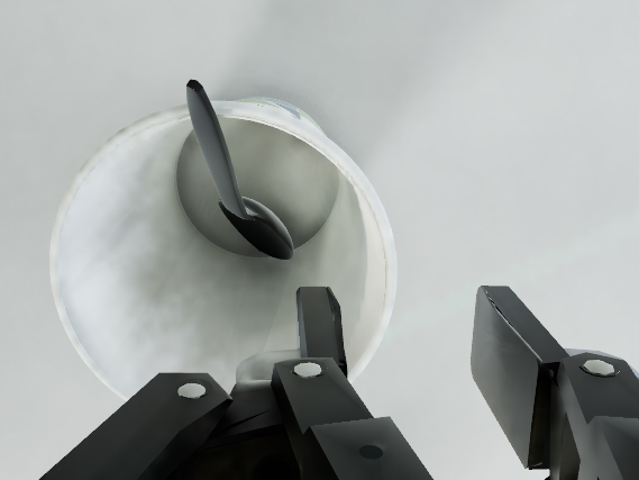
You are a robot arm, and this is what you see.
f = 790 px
Side offset from my fingertips to the black plastic spoon near column 225, row 179 in m? Tell me briefly. -> 0.040 m to the left, more or less.
How far must I translate sideways so my jaws align with the spot at pixel column 135, row 111 in m? Tell me briefly. -> About 0.076 m to the left.
In the wrist cam view, is the black plastic spoon near column 225, row 179 up or down from where the gripper points, and by how much in m? Tell me briefly. -> Move 0.022 m up.
